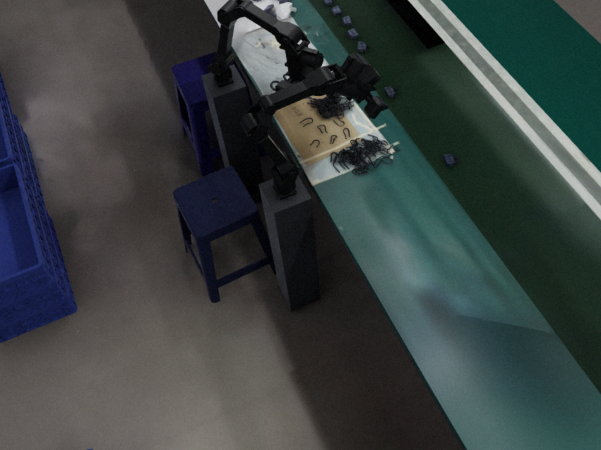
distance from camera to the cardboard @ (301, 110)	2.46 metres.
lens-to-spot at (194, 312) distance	2.86 metres.
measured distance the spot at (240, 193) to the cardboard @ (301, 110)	0.43 metres.
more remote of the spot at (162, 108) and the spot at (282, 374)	The spot at (162, 108).
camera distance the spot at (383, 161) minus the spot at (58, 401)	-0.37 metres.
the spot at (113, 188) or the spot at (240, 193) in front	The spot at (240, 193).
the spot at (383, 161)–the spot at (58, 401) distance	1.64 metres.
